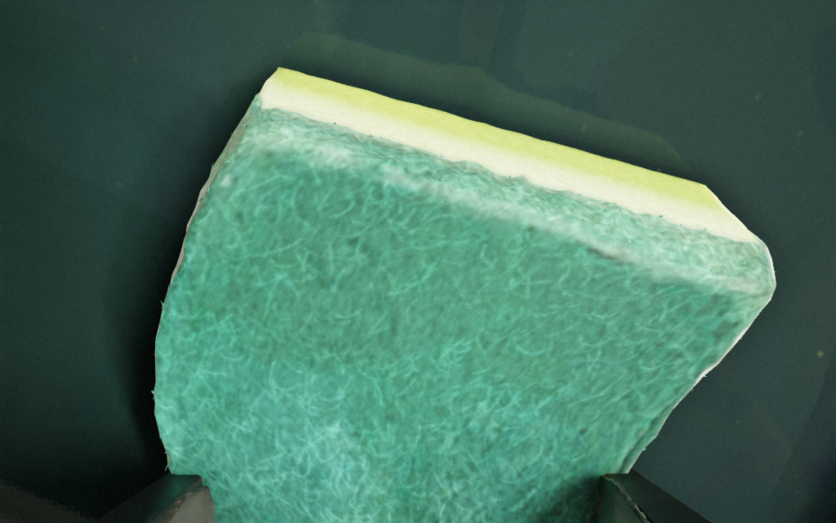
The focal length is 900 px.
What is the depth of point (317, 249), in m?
0.104
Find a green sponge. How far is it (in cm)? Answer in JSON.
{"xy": [422, 373], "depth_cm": 11.1}
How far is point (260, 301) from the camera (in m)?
0.107
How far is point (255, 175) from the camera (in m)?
0.101
